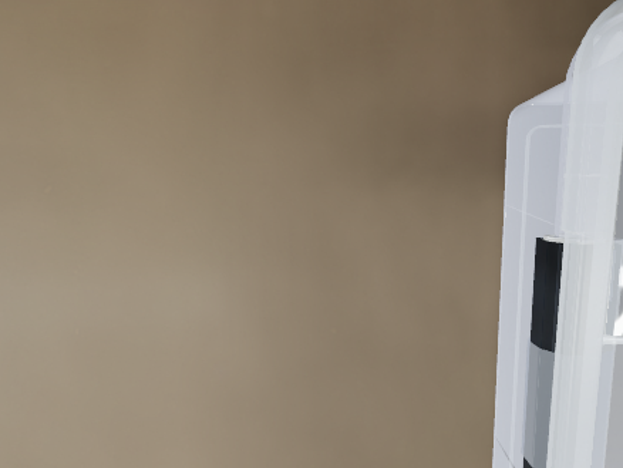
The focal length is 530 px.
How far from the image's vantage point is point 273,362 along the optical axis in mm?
431

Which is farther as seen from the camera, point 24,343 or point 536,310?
point 24,343

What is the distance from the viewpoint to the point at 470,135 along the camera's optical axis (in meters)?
0.41

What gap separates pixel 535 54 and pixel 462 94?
59 millimetres

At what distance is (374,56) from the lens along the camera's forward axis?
0.40 metres

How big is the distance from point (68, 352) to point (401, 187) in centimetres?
30.1

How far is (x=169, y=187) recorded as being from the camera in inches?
16.23

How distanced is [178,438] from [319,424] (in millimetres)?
121

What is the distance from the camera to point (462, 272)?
42.4 cm

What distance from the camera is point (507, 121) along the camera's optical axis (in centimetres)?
41.1

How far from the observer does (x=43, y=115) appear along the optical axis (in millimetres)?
404

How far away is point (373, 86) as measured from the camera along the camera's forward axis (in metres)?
0.41

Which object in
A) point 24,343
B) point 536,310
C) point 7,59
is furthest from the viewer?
point 24,343

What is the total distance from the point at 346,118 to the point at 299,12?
0.08 meters

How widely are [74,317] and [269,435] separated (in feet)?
0.62

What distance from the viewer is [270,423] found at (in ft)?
1.44

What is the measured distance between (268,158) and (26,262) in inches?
8.24

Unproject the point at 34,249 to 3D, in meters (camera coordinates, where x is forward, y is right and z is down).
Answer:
(0.416, -0.219, 0.014)

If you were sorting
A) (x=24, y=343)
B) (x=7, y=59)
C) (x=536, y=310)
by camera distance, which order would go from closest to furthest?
(x=536, y=310) < (x=7, y=59) < (x=24, y=343)

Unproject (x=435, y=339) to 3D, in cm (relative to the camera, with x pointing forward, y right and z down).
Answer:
(43.1, 10.3, 8.8)

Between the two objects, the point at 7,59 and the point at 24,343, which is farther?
the point at 24,343

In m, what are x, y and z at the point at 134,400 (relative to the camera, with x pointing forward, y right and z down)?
(0.432, -0.149, 0.141)
